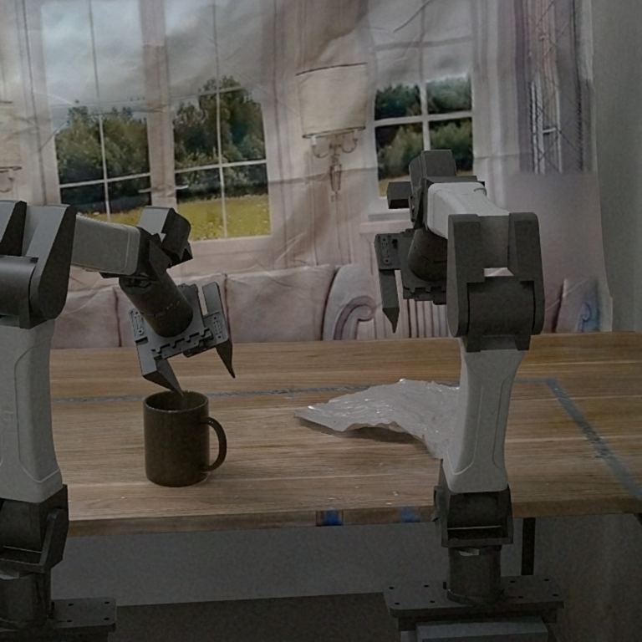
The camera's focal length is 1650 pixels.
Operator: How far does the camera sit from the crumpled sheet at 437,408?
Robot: 2.50m
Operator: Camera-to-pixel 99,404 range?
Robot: 2.53m
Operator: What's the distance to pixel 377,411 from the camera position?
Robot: 2.46m
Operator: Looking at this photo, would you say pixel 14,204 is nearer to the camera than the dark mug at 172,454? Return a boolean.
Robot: True
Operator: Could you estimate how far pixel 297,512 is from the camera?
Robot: 2.13m
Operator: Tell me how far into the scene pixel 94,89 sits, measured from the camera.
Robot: 2.62m
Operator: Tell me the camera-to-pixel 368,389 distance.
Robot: 2.57m
